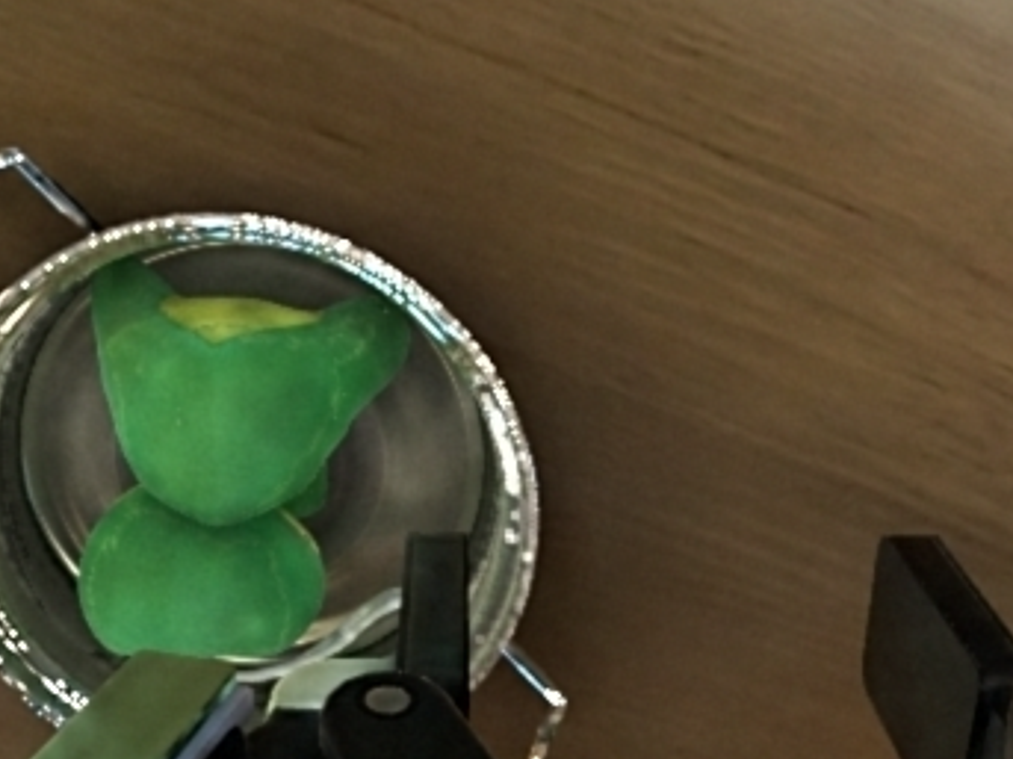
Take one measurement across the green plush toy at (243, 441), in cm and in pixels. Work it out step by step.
True span: about 5.9 cm
Endpoints: (233, 658), (251, 298)
Span in the image = sqrt((251 - 233)^2 + (658 - 298)^2) = 360 px
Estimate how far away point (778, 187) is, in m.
0.229
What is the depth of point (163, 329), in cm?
21.0
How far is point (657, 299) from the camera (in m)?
0.235
